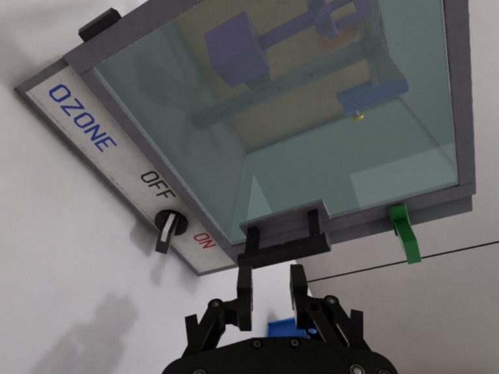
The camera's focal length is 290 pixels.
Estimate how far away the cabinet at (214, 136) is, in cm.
19.0
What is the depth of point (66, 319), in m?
0.172
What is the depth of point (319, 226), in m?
0.207
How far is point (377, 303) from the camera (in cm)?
66.7
